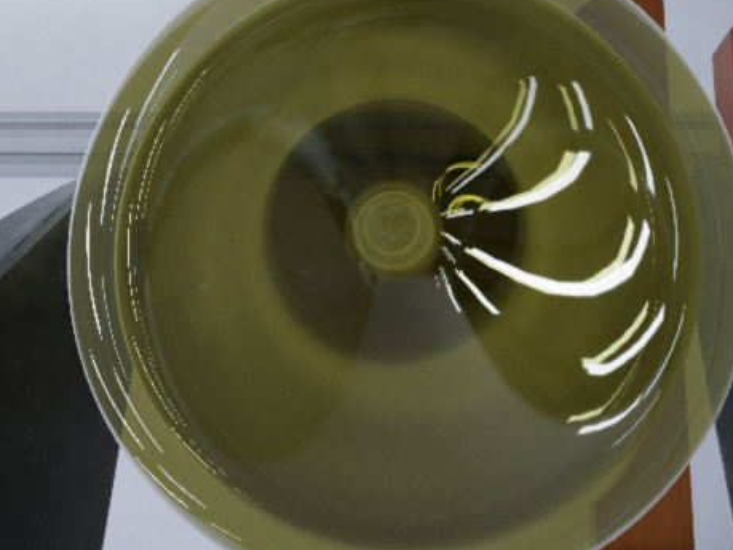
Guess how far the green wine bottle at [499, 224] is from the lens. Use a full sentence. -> The green wine bottle at [499, 224] appears at a camera distance of 5.0 in.
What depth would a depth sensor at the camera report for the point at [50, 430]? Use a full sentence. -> The camera is separated from the point at [50, 430] by 4.6 in.
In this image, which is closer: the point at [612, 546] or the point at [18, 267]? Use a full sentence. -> Of the point at [18, 267] and the point at [612, 546], the one nearer the lens is the point at [18, 267].
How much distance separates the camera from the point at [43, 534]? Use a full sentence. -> As far as I can tell, the point at [43, 534] is 4.5 in from the camera.
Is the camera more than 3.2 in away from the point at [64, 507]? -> yes
